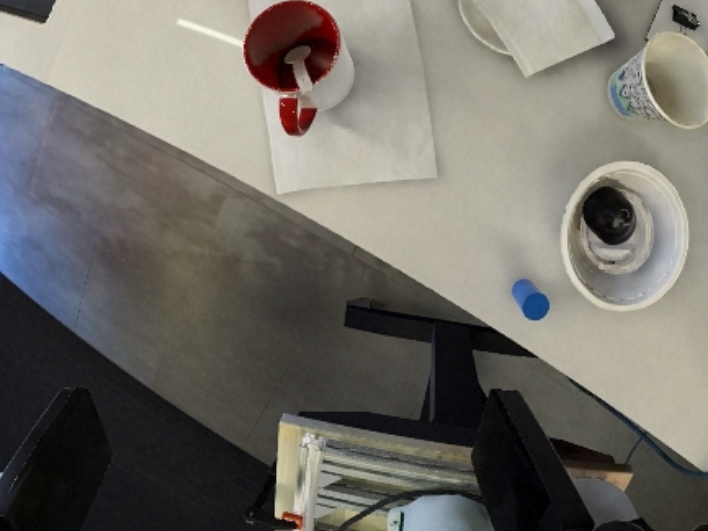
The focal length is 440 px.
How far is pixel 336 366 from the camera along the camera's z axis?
1.481 meters

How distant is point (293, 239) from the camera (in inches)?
55.40

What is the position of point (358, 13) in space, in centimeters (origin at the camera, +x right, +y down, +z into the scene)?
(1.1, -27.9, 43.4)

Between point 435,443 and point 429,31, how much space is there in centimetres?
57.1

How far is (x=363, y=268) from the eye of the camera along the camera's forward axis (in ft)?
4.562

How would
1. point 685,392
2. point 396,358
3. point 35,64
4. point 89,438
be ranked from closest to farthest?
point 89,438
point 685,392
point 35,64
point 396,358

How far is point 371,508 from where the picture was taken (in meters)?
0.597

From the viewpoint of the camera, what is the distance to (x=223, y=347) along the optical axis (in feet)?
5.051

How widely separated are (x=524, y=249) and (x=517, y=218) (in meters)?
0.035

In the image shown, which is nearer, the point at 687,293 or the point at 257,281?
the point at 687,293

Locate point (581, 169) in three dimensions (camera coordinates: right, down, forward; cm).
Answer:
(25.0, -10.9, 43.5)

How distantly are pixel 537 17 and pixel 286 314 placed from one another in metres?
1.234

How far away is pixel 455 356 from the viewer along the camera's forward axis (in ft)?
3.332

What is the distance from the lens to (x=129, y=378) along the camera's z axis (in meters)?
1.660

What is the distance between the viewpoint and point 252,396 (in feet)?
5.136

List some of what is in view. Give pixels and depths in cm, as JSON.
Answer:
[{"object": "paper cup", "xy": [667, 69], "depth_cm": 34.7}, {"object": "white bowl", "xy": [648, 286], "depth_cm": 40.6}]

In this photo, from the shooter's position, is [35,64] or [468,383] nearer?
[35,64]

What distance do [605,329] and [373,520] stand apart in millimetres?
498
